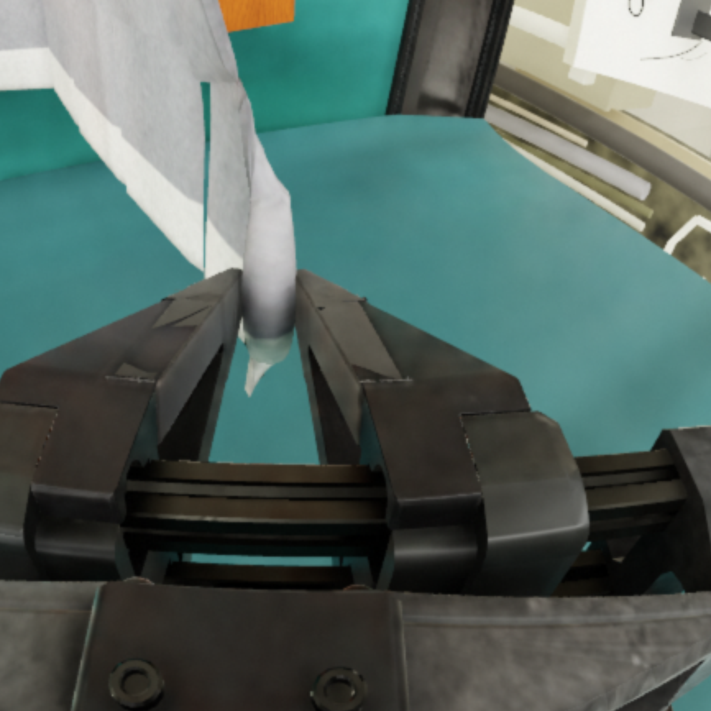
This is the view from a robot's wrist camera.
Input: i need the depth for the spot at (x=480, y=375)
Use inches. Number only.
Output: 3.7
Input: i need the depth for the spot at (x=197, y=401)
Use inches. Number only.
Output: 5.2
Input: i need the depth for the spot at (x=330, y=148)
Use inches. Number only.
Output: 25.3
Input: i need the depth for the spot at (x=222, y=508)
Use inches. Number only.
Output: 3.3
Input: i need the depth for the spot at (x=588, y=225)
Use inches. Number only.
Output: 26.7
